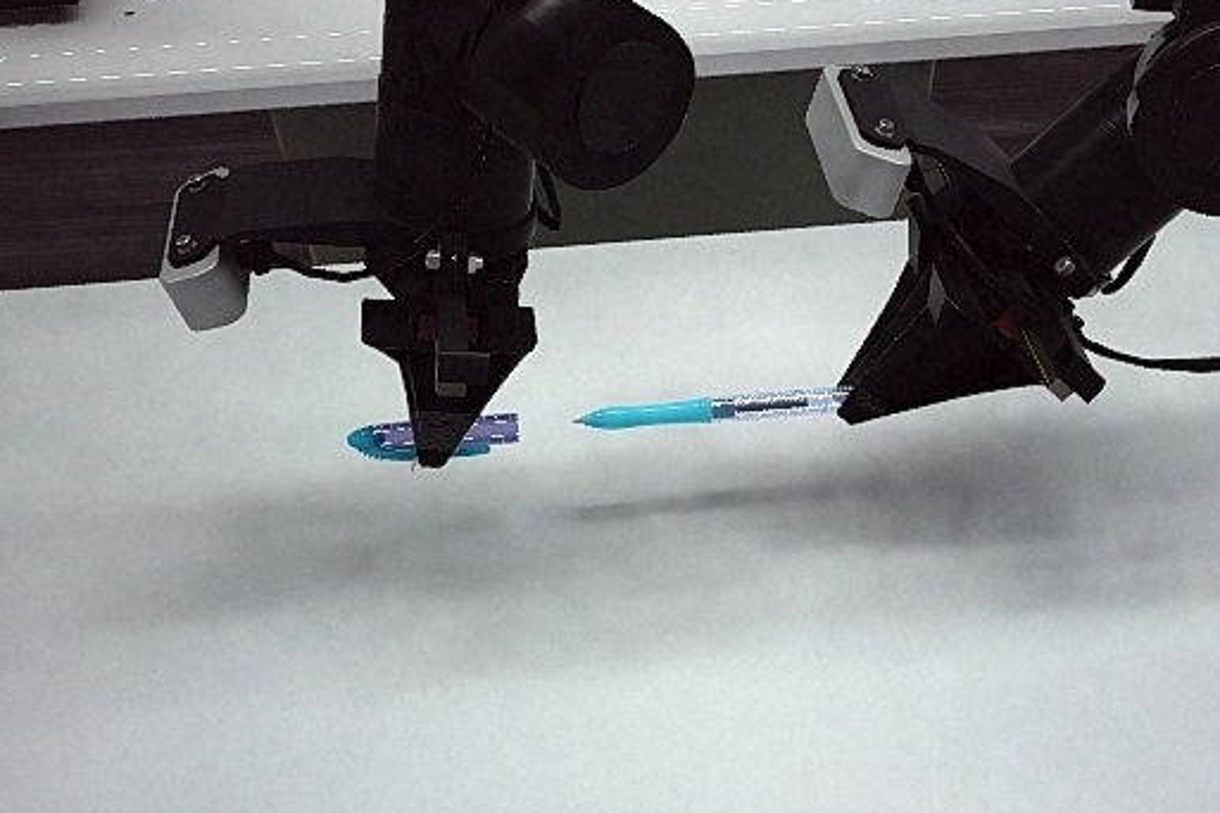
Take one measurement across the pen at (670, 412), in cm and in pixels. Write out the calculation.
True size ≈ 10.8 cm
Opposite edges: (573, 421), (846, 398)
Size in pixels = √((846 − 573)² + (421 − 398)²) = 274 px
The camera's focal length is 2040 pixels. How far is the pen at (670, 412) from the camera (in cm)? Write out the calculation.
Distance from the camera = focal length × true size ÷ size in pixels = 2040 × 10.8 ÷ 274 = 80.4 cm
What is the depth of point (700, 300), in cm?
96.4
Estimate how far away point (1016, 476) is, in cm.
84.1
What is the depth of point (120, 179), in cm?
255.2
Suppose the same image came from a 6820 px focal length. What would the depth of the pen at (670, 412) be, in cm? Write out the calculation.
Distance from the camera = focal length × true size ÷ size in pixels = 6820 × 10.8 ÷ 274 = 268.8 cm
